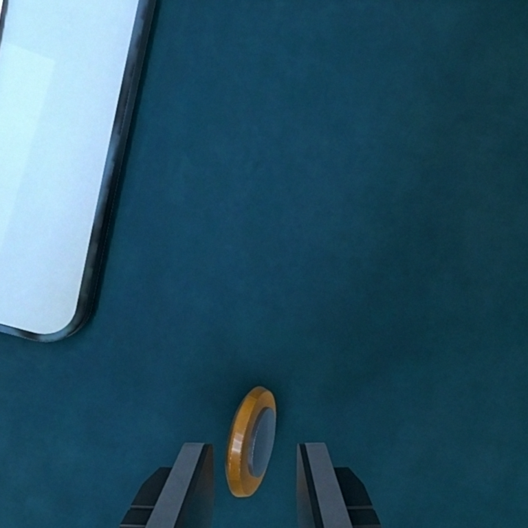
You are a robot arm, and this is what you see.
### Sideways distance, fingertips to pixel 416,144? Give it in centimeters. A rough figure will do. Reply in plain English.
Measured left/right from the fingertips, pixel 416,144 sits 6 cm right.

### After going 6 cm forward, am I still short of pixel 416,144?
No.

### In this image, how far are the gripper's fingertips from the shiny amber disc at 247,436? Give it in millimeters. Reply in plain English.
From the end effector fingertips to the shiny amber disc at 247,436 it is 14 mm.

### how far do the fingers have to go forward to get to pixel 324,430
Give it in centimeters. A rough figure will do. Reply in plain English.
The fingertips would come level with pixel 324,430 after a forward move of 4 cm.

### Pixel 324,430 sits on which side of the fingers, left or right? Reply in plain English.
To reach pixel 324,430, the hand has to go right.

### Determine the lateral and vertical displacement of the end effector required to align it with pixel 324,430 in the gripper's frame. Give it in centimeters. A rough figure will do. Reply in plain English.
To center pixel 324,430 on the tool axis, the gripper moves 2 cm right and 1 cm down.

